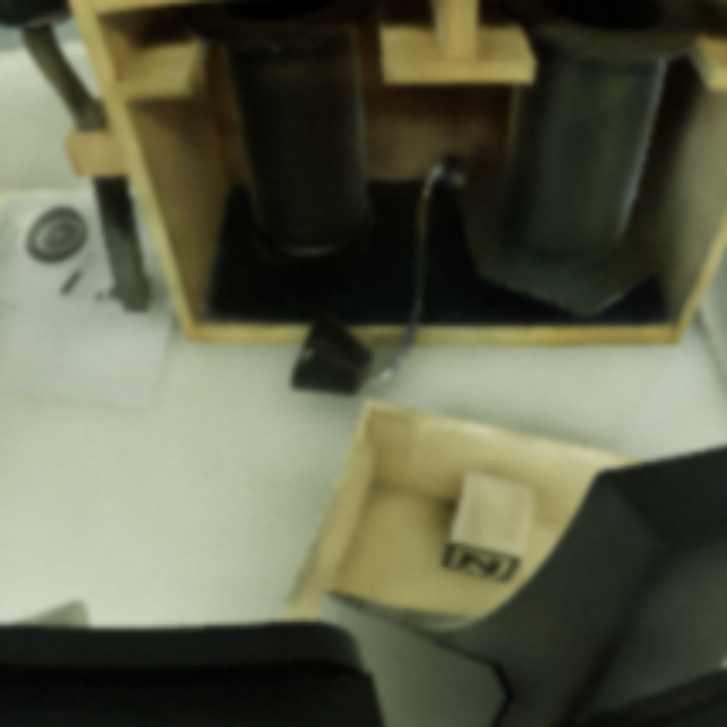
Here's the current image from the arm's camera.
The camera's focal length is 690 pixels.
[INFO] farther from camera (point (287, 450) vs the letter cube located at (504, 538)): point (287, 450)
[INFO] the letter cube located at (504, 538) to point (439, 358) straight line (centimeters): 11
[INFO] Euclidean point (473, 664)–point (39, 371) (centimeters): 31
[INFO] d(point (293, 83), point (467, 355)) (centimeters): 16
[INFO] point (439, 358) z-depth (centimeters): 34
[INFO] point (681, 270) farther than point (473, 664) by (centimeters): 24
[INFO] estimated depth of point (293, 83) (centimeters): 25
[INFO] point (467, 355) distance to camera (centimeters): 34
